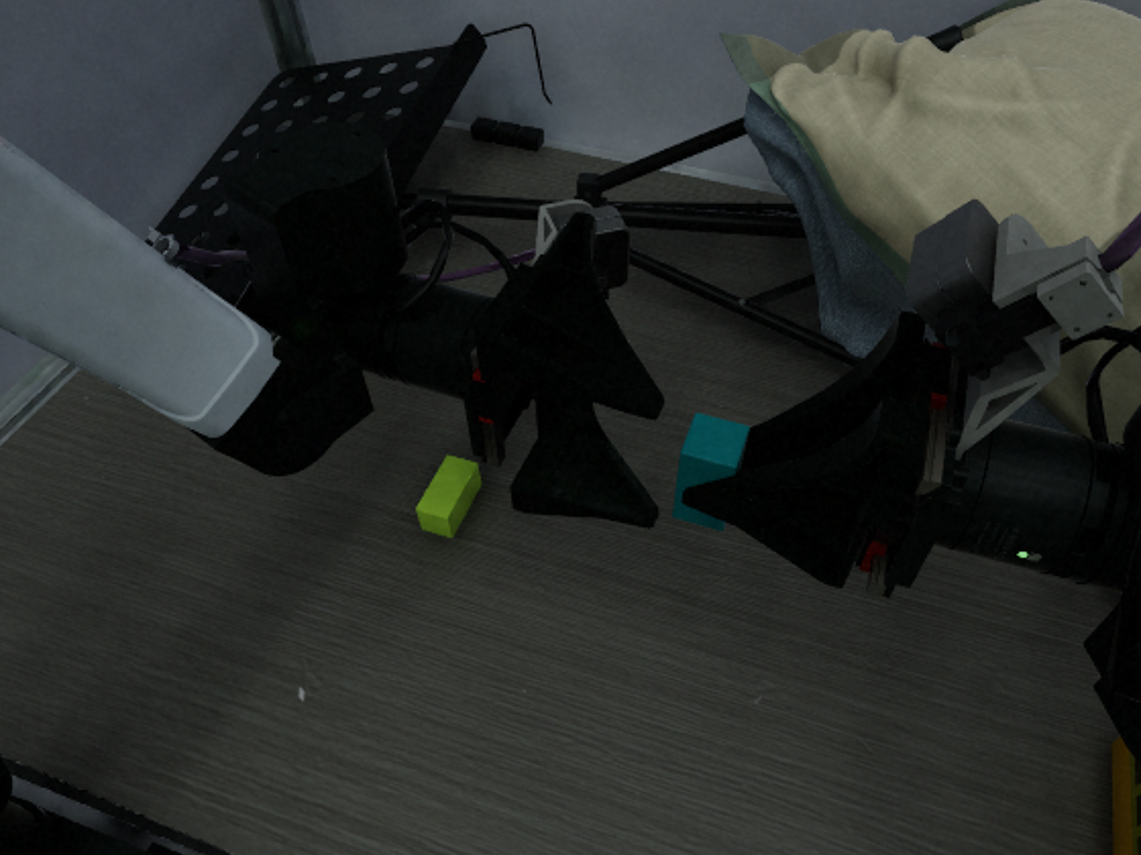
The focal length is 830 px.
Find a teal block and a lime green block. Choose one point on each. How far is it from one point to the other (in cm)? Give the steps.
Teal block: pixel (710, 463), depth ≈ 36.4 cm
Lime green block: pixel (461, 481), depth ≈ 57.8 cm
Offset across the image ≈ 14.8 cm
Depth offset = 57.8 - 36.4 = 21.4 cm
Distance = sqrt(offset across the image^2 + depth offset^2) = sqrt(14.8^2 + 21.4^2) = 26.0 cm
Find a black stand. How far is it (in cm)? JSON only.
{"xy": [451, 78], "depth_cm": 76.1}
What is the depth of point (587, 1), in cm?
78.8
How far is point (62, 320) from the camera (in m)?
0.294
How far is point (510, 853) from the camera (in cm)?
45.6
